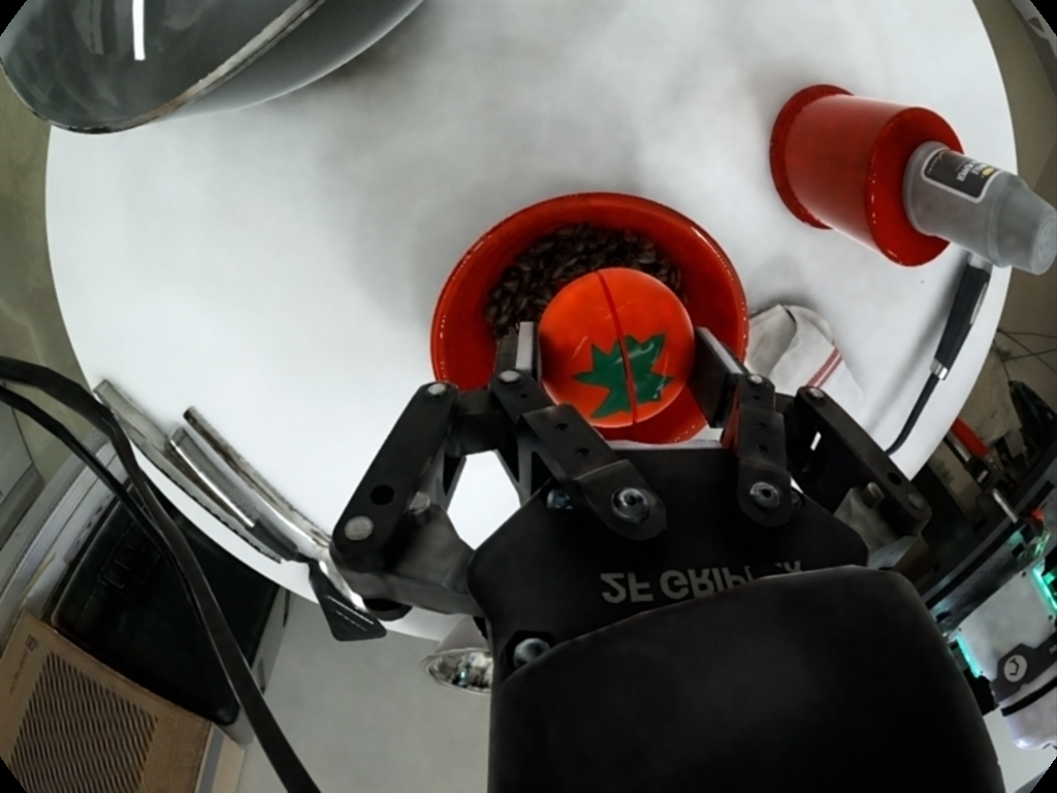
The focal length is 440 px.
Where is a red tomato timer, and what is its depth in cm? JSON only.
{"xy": [602, 331], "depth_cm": 13.4}
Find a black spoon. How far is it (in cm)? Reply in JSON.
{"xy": [969, 300], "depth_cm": 21.5}
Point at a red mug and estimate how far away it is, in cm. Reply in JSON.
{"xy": [858, 184], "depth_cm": 13.8}
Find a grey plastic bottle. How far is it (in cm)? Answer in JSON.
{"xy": [982, 200], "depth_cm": 8.8}
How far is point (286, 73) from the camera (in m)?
0.120
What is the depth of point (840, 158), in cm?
14.5
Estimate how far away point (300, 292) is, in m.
0.250
